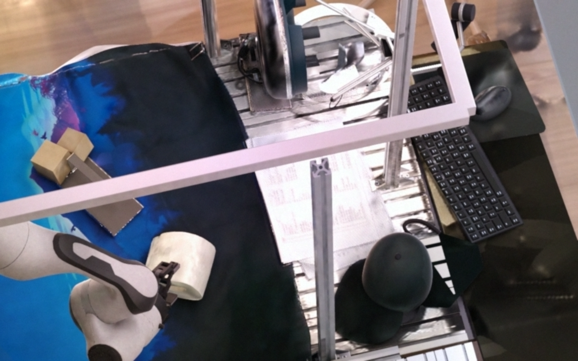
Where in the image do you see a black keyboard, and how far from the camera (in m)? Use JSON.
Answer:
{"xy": [476, 187], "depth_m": 4.469}

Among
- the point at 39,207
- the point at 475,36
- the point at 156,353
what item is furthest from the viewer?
the point at 475,36

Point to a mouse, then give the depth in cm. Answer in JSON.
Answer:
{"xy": [495, 98], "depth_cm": 452.4}

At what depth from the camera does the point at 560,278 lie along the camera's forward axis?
4.39m

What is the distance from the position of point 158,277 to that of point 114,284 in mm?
249

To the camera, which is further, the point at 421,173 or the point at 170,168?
the point at 421,173

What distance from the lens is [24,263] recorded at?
3.85 m

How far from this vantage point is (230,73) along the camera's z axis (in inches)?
180.83

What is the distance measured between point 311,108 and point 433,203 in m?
0.34

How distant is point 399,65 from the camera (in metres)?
3.94

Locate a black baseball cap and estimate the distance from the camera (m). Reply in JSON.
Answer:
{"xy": [363, 309], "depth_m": 4.327}

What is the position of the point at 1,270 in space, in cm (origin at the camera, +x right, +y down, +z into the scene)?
(-52.7, 16.5, 385.8)

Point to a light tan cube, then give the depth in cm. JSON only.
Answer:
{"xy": [58, 168], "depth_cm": 444.7}

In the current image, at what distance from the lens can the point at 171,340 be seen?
4.34 m

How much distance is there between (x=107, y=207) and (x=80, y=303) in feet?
1.58

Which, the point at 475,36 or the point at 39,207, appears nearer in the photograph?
the point at 39,207

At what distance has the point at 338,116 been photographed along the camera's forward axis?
4.54 m

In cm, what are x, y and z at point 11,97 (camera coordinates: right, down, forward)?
(-60.3, -18.0, 458.1)

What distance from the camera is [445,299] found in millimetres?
4362

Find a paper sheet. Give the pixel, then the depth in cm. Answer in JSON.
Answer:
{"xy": [381, 221], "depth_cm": 443.3}

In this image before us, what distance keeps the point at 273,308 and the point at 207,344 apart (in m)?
0.15

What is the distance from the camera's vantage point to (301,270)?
14.428 ft
